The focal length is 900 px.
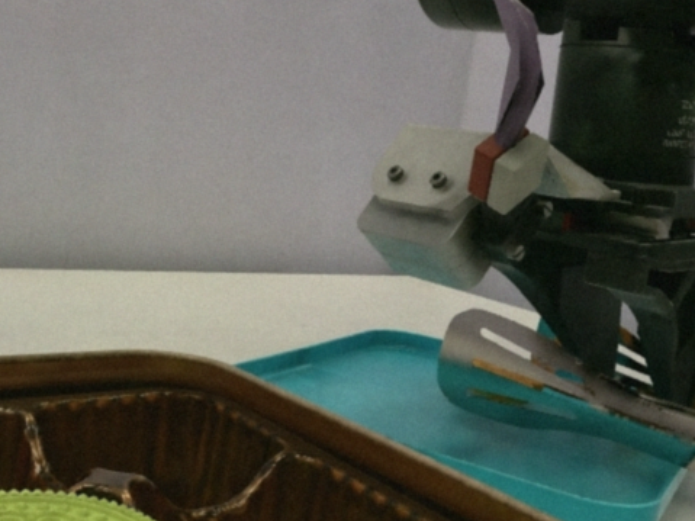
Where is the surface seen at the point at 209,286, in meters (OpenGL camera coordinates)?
(-0.100, -0.019, -0.655)

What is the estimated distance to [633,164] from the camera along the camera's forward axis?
1.055ft

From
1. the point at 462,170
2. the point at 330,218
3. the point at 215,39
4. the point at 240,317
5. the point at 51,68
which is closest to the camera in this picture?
the point at 462,170

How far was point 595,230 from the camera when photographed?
322 mm

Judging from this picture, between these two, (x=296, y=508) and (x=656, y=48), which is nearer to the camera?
(x=296, y=508)

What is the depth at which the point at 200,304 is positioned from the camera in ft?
1.926

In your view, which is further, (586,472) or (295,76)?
(295,76)

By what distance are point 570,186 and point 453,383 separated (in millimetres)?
127

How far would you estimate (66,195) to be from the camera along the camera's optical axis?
0.646 metres

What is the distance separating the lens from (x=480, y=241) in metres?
0.276

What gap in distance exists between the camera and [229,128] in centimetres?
72.1

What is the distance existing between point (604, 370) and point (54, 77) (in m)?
0.425

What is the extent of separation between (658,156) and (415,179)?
0.094 meters

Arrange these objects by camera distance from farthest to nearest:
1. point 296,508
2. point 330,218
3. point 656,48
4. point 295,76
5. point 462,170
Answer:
1. point 330,218
2. point 295,76
3. point 656,48
4. point 462,170
5. point 296,508

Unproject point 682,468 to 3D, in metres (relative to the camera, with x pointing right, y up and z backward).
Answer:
(0.128, -0.079, -0.339)

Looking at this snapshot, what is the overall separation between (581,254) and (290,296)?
0.312 metres

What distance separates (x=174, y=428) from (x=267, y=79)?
21.93 inches

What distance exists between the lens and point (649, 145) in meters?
0.320

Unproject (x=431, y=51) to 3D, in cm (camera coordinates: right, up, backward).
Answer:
(7.9, 19.5, -84.5)

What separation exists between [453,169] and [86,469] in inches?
5.83

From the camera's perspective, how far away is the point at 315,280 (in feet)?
2.464

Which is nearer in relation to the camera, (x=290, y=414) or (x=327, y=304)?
(x=290, y=414)

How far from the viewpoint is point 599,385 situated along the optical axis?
348mm
